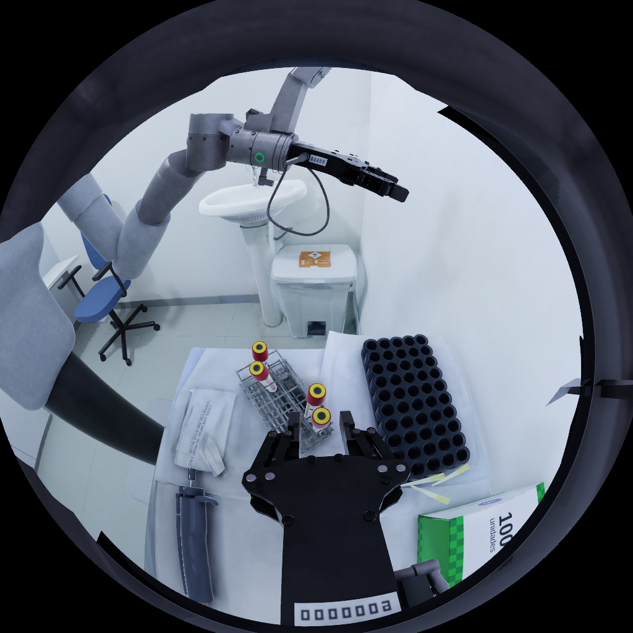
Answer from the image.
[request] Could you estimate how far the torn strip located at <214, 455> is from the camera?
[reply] About 20.3 cm.
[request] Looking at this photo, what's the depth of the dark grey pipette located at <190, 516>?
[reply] About 13.7 cm.
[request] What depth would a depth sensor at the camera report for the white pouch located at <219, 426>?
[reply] About 23.1 cm.
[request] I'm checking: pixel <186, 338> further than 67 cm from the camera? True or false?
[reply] True.
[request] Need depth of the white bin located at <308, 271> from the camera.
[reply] About 97.9 cm.
